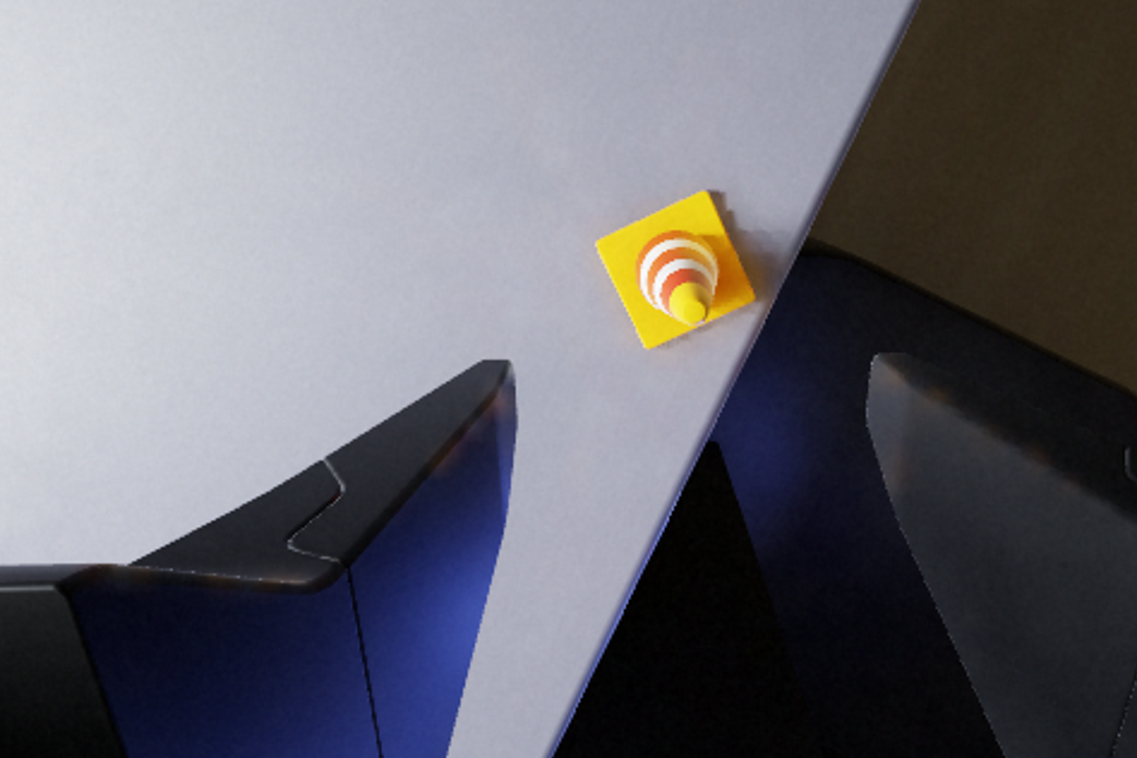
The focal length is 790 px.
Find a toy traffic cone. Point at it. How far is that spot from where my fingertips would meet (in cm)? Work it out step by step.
Where the fingertips would meet: at (692, 395), depth ≈ 10.7 cm
Toy traffic cone: at (704, 277), depth ≈ 15.1 cm
Forward = object depth − fingertip depth = 15.1 − 10.7 = 4.4 cm
Right of the fingertips ≈ 0.6 cm
Down from the fingertips ≈ -1.7 cm
Straight-line distance = √(forward² + right² + down²) = √(4.4² + 0.6² + (-1.7)²) = 4.8 cm
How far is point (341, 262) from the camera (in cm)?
18.0
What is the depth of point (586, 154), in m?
0.176
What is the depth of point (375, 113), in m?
0.174
